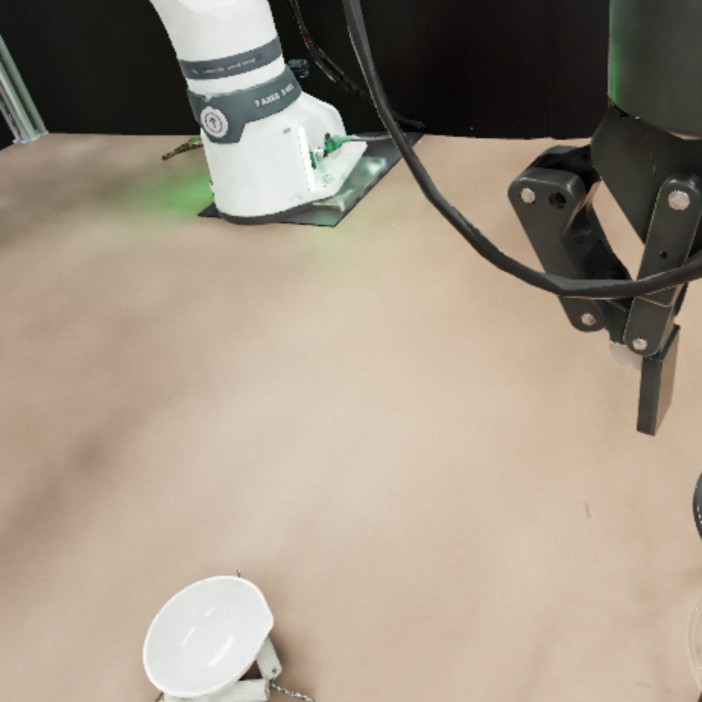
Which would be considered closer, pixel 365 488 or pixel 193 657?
pixel 193 657

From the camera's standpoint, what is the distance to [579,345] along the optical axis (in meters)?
0.53

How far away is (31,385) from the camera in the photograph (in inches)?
25.77

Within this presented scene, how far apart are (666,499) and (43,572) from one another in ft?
1.33

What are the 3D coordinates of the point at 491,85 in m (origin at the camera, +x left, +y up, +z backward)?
(-0.181, 0.335, -0.836)

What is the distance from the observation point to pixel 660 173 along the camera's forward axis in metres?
0.18

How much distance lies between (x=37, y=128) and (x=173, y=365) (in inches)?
34.27

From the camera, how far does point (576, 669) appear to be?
34.3cm

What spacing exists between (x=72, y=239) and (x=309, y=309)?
16.01 inches

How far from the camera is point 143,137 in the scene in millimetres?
1171

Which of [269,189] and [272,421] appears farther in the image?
[269,189]

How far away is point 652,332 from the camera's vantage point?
21.1 cm

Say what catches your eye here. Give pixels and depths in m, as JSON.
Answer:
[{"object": "white bowl", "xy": [199, 660], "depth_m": 0.386}, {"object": "white clay triangle", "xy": [252, 687], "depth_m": 0.367}]

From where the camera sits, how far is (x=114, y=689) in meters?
0.40

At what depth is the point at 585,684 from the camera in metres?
0.34

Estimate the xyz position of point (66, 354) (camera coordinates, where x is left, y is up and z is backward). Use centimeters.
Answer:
(26.8, -0.2, -68.3)

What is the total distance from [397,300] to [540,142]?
0.36m

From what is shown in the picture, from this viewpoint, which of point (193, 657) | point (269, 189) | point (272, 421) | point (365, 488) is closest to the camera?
point (193, 657)
